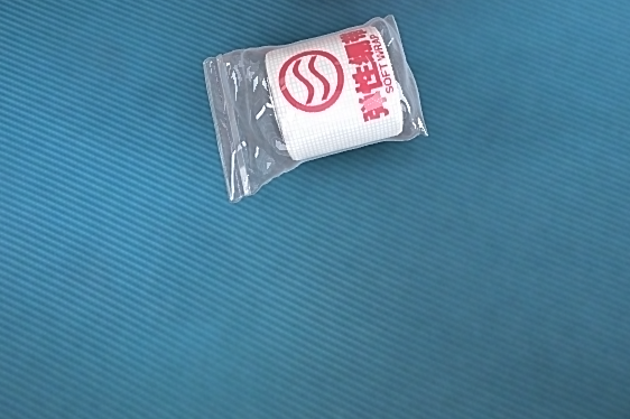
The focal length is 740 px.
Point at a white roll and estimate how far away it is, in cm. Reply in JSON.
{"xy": [279, 126], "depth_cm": 21.8}
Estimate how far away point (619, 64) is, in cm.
25.7
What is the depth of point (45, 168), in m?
0.254
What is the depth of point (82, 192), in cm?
25.0
